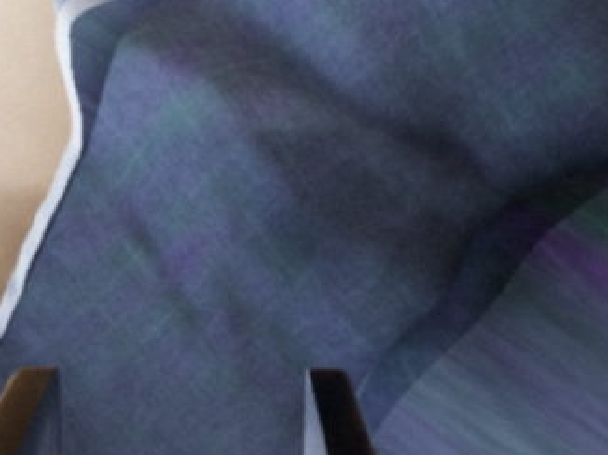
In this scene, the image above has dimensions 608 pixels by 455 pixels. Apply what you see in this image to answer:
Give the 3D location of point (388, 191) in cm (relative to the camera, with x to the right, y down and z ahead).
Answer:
(1.6, -0.8, 13.7)

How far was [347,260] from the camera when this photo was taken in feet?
0.447

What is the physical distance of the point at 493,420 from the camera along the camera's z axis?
134 mm

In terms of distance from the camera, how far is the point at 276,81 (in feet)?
0.441

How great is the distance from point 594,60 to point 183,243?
0.088 metres

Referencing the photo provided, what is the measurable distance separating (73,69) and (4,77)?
62 millimetres

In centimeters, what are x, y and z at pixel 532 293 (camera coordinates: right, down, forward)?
(4.0, 1.1, 13.4)

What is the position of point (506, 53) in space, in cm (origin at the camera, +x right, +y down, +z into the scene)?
(3.9, -3.5, 13.8)

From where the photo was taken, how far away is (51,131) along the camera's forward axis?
0.645 ft

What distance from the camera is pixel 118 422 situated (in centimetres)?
15.1

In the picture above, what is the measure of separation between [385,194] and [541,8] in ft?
0.152

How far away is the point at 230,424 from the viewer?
151 millimetres

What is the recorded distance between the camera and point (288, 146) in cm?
13.2

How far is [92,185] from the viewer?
144 mm

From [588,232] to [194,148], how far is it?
7.4 centimetres

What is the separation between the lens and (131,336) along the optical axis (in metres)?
0.147
